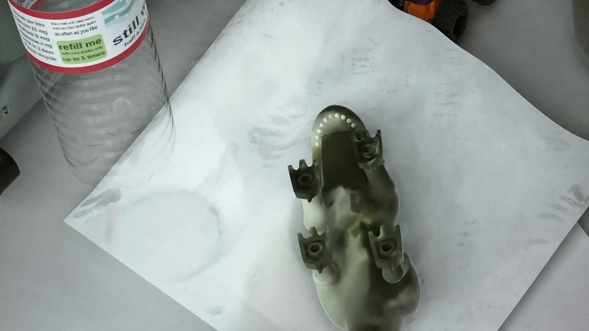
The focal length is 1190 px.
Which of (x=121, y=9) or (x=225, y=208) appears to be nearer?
(x=121, y=9)

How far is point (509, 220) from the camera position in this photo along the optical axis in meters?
0.596

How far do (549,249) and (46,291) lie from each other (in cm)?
25.3

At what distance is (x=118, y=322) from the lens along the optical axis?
592 mm

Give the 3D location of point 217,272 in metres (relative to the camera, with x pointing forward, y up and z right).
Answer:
(0.599, -0.054, -0.039)

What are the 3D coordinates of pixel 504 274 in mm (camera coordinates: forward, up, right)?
(579, -53, 102)

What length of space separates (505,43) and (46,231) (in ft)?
0.922

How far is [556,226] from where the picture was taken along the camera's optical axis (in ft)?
1.939

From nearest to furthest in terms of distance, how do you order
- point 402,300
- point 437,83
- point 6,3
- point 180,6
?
point 402,300, point 6,3, point 437,83, point 180,6

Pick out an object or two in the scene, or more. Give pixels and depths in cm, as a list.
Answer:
- green toy dinosaur [344,198]: 56.5 cm

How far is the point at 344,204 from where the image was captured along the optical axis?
1.846ft

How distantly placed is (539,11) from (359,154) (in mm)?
206

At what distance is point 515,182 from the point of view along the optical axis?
0.606m

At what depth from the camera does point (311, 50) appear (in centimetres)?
66.0

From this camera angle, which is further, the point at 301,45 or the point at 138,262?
the point at 301,45

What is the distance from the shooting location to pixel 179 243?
0.615m

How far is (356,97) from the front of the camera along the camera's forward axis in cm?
65.0

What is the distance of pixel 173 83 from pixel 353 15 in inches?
4.40
